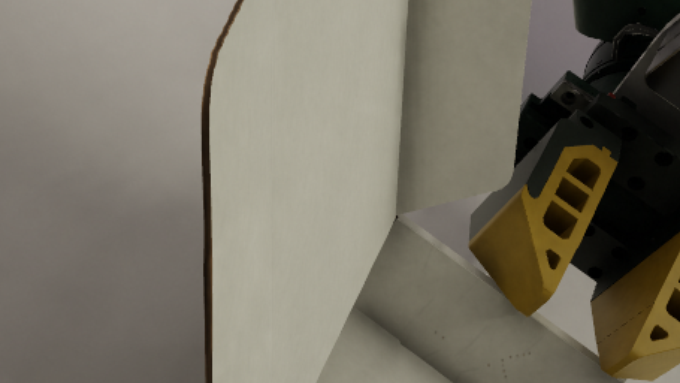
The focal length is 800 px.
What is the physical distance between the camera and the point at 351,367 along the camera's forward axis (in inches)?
10.43

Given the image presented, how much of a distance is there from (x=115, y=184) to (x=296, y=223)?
14.1 centimetres

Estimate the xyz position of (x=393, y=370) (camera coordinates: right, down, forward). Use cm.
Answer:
(1.8, 6.1, 27.8)

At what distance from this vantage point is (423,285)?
28.5 cm

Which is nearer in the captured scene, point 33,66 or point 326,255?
point 326,255

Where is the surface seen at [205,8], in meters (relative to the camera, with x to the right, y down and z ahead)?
(-0.080, -0.109, 0.468)

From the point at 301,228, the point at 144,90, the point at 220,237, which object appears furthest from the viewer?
the point at 144,90

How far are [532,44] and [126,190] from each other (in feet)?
1.94

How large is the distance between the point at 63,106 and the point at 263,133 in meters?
0.20

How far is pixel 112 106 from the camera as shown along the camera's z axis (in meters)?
0.31

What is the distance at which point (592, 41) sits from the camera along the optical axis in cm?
77.1

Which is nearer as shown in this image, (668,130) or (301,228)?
(301,228)

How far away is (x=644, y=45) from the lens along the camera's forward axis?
0.38 m

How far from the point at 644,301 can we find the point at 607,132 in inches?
2.48

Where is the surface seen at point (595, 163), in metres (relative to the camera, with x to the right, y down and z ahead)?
(0.090, -0.010, 0.287)

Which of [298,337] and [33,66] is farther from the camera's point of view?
[33,66]

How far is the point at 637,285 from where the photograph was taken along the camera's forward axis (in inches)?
11.69

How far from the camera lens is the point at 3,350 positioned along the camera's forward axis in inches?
7.50

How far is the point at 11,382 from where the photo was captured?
185 mm

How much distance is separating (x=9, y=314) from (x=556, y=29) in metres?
0.67

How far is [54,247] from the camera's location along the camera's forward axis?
0.23 m

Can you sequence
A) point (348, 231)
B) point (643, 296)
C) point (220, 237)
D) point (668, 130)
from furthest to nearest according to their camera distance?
1. point (668, 130)
2. point (643, 296)
3. point (348, 231)
4. point (220, 237)

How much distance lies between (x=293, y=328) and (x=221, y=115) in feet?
0.24
